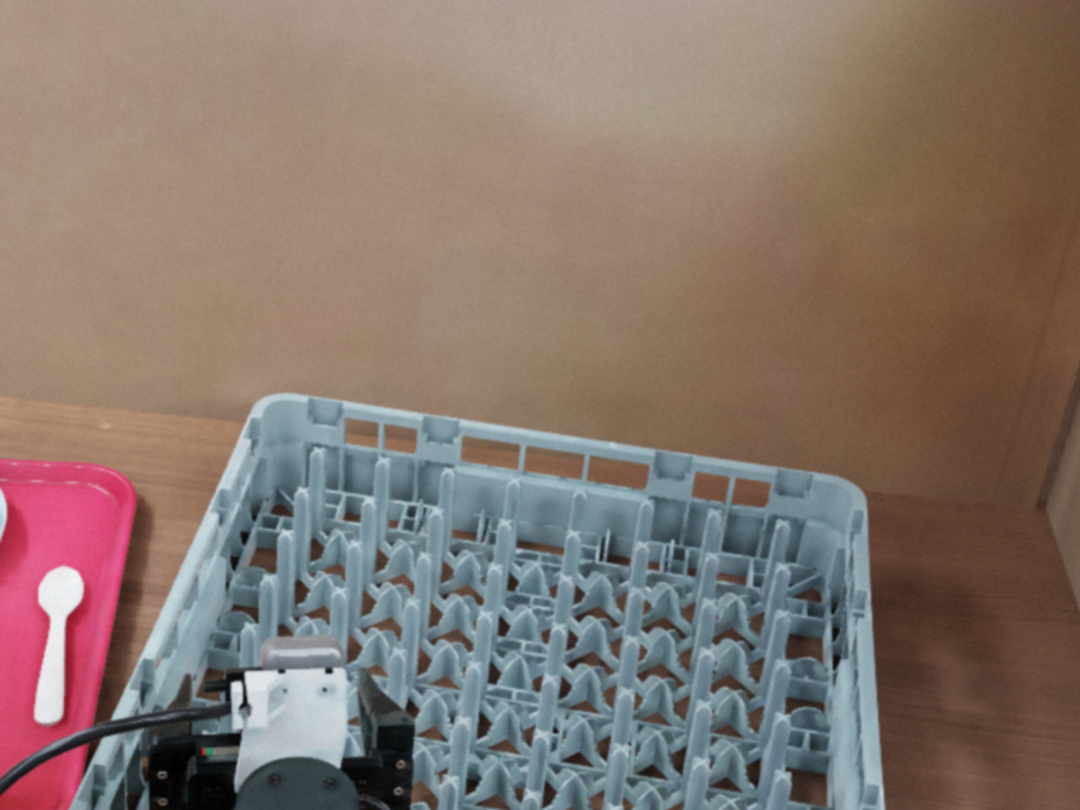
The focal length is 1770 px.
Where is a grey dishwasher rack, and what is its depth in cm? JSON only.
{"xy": [661, 527], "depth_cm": 145.7}
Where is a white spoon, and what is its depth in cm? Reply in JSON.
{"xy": [68, 596], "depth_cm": 136.0}
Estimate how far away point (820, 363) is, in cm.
149.3
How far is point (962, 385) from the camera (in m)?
1.491
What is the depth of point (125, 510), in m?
1.439
